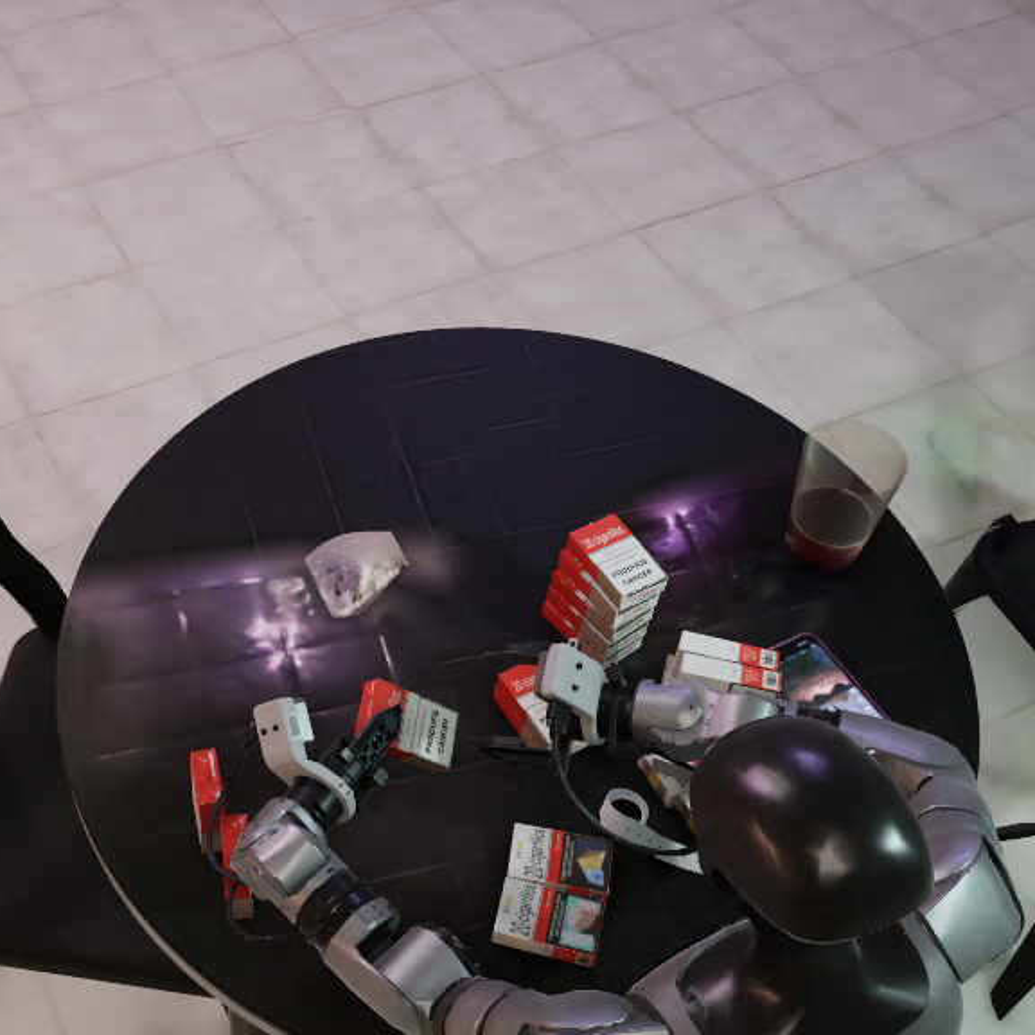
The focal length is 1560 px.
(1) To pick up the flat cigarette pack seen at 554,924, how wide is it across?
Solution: 0.06 m
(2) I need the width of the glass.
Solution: 0.10 m
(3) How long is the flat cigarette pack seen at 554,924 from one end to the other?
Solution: 0.09 m
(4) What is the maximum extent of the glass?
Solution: 0.16 m
